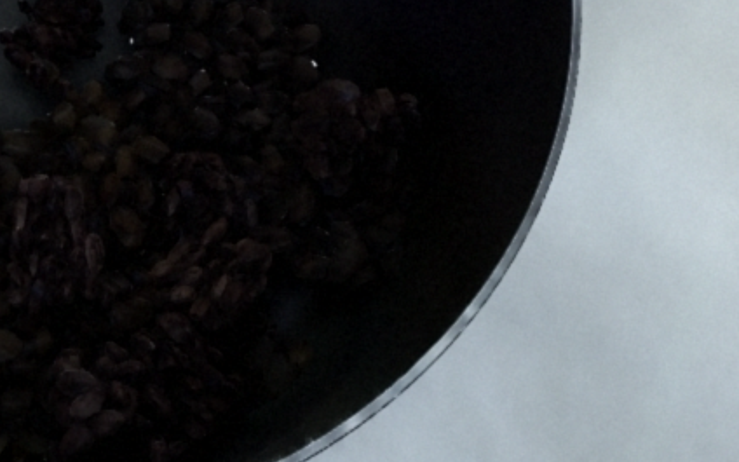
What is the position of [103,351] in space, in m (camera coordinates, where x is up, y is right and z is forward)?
(-0.033, -0.074, 0.244)

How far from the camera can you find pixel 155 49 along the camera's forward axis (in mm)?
281

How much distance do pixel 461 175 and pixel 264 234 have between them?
6.0 centimetres

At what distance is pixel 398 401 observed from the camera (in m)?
0.28

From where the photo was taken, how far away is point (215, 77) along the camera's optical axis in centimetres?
28.7

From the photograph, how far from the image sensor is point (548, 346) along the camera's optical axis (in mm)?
300

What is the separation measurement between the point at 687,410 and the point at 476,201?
0.13 m

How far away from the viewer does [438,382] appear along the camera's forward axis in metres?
0.28

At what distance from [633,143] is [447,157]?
0.10m

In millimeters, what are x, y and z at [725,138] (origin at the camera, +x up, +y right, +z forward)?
(30, 117, 347)

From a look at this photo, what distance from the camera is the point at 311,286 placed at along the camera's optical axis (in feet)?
0.88

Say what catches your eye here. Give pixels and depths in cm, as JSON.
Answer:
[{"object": "dark beans", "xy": [93, 417], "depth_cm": 21.9}]

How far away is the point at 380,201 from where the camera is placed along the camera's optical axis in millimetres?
279

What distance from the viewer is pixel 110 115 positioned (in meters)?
0.27

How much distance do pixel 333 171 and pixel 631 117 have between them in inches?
4.72
